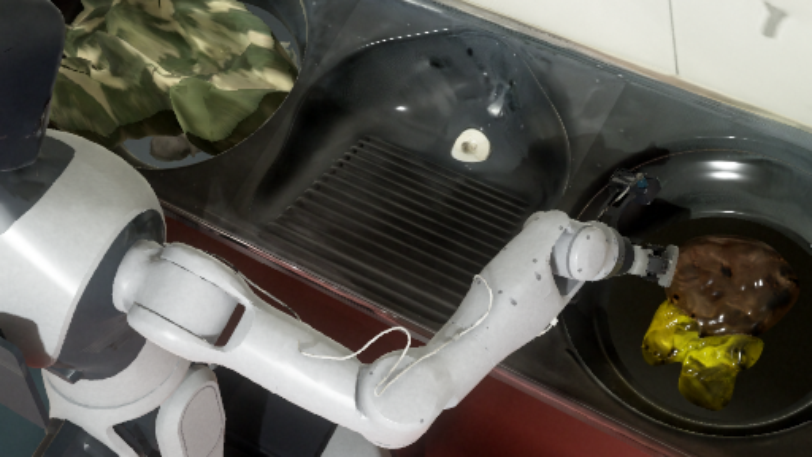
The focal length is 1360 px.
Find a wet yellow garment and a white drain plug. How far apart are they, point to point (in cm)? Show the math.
Wet yellow garment: at (723, 356), depth ≈ 195.4 cm
White drain plug: at (484, 154), depth ≈ 219.6 cm
Difference in the image plane ≈ 44.8 cm
Depth difference = 219.6 - 195.4 = 24.2 cm
Total distance = √(difference in the image plane² + depth difference²) = √(44.8² + 24.2²) = 50.9 cm
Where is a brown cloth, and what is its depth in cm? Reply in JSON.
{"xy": [725, 272], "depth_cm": 199.8}
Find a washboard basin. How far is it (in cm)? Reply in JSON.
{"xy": [406, 234], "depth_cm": 207.5}
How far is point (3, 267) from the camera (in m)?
1.62
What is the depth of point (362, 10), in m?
2.20
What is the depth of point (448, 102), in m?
2.23
